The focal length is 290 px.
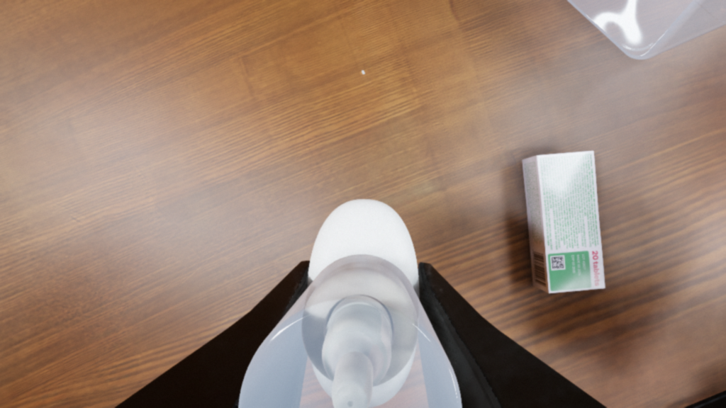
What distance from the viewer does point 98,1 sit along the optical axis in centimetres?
26.1

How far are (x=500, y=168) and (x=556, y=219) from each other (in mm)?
63

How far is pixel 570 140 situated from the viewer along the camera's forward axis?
0.884 feet

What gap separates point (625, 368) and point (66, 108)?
567 millimetres

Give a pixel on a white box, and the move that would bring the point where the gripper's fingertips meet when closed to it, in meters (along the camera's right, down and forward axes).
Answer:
(570,199), offset (0.175, -0.029, 0.143)

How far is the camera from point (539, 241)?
9.85 inches

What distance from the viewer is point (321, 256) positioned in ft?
0.27

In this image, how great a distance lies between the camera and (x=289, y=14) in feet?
0.87

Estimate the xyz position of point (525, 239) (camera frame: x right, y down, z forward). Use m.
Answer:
(0.151, 0.033, 0.268)

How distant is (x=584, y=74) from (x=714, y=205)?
175mm

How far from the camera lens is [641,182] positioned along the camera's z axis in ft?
0.89

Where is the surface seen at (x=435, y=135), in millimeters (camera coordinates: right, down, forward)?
(67, -63, 267)

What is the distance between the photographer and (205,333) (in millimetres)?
261

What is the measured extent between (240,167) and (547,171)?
26.8 cm

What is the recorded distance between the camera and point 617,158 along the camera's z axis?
0.887 ft
